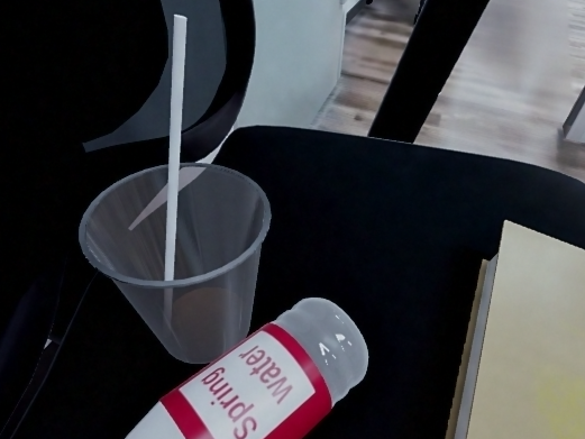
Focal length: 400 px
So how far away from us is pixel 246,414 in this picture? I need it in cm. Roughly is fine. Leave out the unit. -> 19
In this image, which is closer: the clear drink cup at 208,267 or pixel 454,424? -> pixel 454,424
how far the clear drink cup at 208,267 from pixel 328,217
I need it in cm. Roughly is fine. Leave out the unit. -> 13
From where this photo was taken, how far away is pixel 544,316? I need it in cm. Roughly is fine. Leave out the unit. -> 24
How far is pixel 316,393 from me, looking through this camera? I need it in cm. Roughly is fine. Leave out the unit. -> 20
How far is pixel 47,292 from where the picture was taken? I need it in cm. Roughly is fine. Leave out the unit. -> 26
